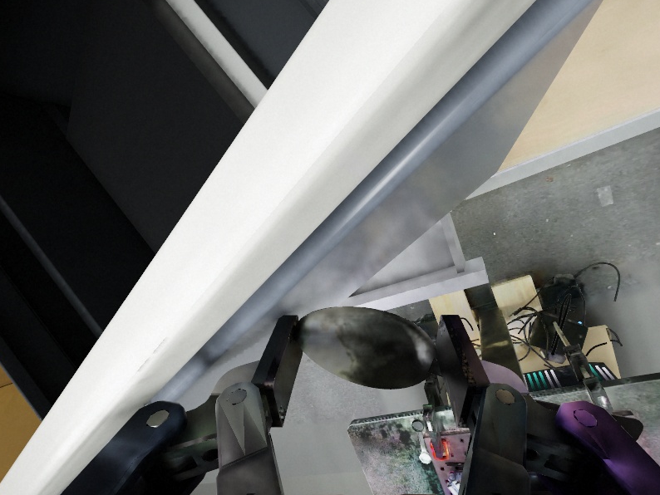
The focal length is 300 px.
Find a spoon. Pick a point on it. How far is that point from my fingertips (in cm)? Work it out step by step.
Where the fingertips would meet: pixel (369, 325), depth ≈ 13.3 cm
Spoon: pixel (372, 335), depth ≈ 12.9 cm
Ahead = object depth − fingertip depth = 12.9 − 13.3 = -0.4 cm
Right of the fingertips ≈ 0.2 cm
Down from the fingertips ≈ 0.4 cm
Total distance = √(ahead² + right² + down²) = √((-0.4)² + 0.2² + 0.4²) = 0.6 cm
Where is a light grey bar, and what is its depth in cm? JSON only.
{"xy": [243, 78], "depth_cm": 29.4}
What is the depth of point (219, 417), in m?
0.078
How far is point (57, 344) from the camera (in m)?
0.241
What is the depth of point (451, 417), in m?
0.505
